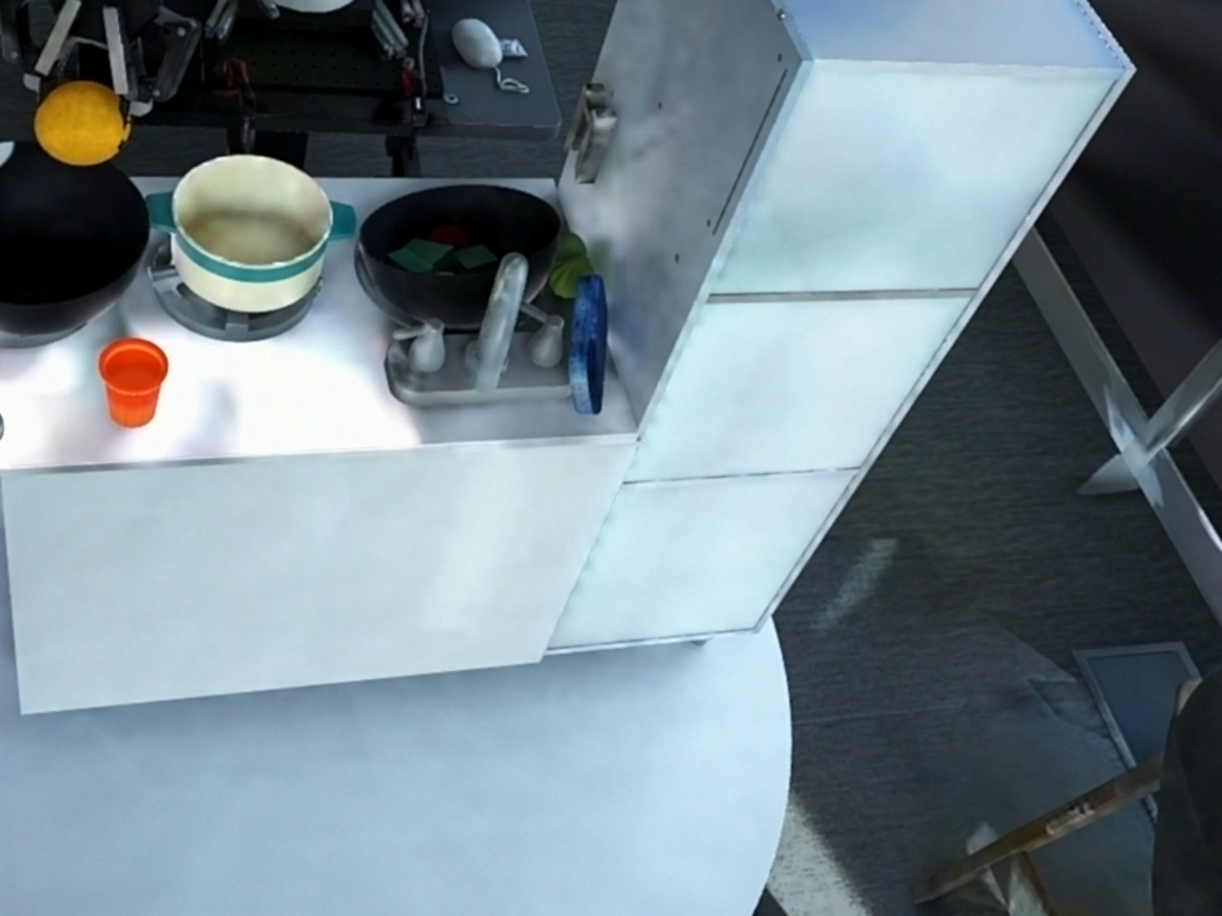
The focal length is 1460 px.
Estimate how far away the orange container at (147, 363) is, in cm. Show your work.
True span ≈ 6.6 cm
Edge pixels: (126, 337), (148, 423)
Span in pixels = √((148 - 126)² + (423 - 337)²) = 89 px
Depth = focal length · true span / span in pixels = 1460 · 6.6 / 89 = 108.3 cm
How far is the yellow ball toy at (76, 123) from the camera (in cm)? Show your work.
True span ≈ 6.2 cm
Edge pixels: (34, 123), (122, 123)
Span in pixels = 122 - 34 = 88 px
Depth = focal length · true span / span in pixels = 1460 · 6.2 / 88 = 102.9 cm
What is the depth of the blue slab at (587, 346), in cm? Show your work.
True span ≈ 12.0 cm
Edge pixels: (583, 414), (593, 274)
Span in pixels = √((593 - 583)² + (414 - 274)²) = 140 px
Depth = focal length · true span / span in pixels = 1460 · 12.0 / 140 = 125.1 cm
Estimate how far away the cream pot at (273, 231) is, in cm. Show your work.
True span ≈ 13.2 cm
Edge pixels: (178, 273), (320, 189)
Span in pixels = √((320 - 178)² + (273 - 189)²) = 165 px
Depth = focal length · true span / span in pixels = 1460 · 13.2 / 165 = 116.8 cm
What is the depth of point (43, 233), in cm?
115.1
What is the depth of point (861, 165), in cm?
101.1
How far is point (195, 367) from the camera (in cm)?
113.7
